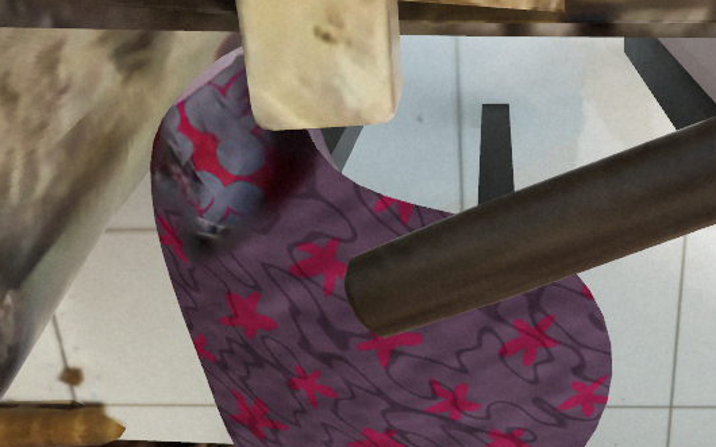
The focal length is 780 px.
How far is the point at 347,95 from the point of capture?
0.157 meters

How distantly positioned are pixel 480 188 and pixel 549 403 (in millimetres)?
221

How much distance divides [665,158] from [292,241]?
0.431m

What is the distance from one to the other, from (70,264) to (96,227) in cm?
5.4

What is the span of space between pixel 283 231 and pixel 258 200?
0.029m

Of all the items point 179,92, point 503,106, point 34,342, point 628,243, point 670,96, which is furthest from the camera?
point 503,106

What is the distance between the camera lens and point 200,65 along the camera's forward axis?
31.68 inches

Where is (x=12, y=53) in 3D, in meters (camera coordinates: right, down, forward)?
(-0.235, -0.118, 0.561)

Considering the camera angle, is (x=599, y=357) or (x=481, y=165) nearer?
(x=599, y=357)

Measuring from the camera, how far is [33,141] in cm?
51.4

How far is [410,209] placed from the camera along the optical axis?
1.883ft

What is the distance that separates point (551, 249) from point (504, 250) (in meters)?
0.010

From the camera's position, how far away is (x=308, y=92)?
15.8 centimetres

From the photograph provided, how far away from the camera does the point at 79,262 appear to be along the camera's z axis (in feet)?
1.778

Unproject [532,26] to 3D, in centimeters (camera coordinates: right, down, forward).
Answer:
(4.2, -4.7, 18.0)

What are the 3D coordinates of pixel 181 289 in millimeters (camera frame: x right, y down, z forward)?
(-134, 50, 629)

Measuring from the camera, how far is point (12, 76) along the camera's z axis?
0.541m

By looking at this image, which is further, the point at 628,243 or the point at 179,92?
the point at 179,92

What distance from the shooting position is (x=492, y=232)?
170 millimetres

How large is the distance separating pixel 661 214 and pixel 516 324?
0.441 meters

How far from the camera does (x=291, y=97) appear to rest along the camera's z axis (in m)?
0.159

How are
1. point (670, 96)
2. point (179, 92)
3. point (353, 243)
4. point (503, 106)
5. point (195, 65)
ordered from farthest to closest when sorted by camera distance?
point (503, 106)
point (195, 65)
point (179, 92)
point (670, 96)
point (353, 243)

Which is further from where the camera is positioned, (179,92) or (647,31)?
(179,92)
